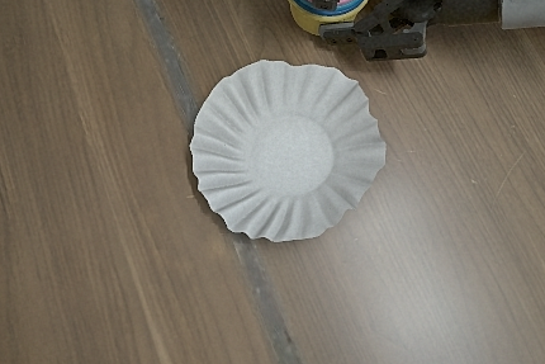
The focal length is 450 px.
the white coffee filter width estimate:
6.9 inches
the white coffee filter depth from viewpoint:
17.4 inches
